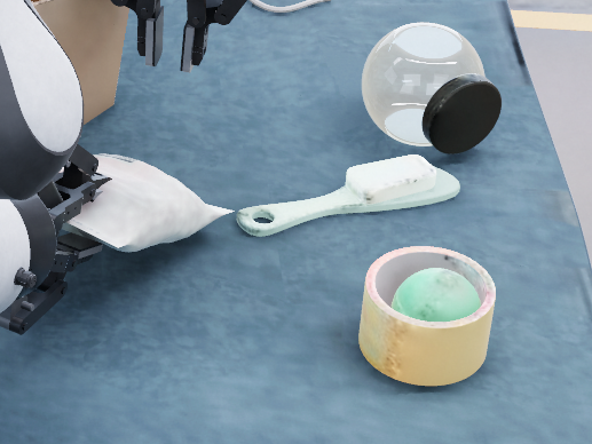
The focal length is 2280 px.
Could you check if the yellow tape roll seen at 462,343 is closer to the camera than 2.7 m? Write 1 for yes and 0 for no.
1
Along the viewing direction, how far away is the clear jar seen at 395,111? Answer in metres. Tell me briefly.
Roughly 1.69 m.
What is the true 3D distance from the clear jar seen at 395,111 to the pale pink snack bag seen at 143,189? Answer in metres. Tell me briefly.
Approximately 0.25 m.
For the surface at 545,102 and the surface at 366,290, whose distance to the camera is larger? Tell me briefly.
Looks like the surface at 545,102.
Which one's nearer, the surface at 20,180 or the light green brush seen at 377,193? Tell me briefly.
Closer: the surface at 20,180
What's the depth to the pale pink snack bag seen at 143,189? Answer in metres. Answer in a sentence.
It's 1.52 m away.
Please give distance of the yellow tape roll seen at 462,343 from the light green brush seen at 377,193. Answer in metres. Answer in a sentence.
I'd say 0.19 m.
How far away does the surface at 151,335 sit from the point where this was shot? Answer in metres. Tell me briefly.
Around 1.53 m.
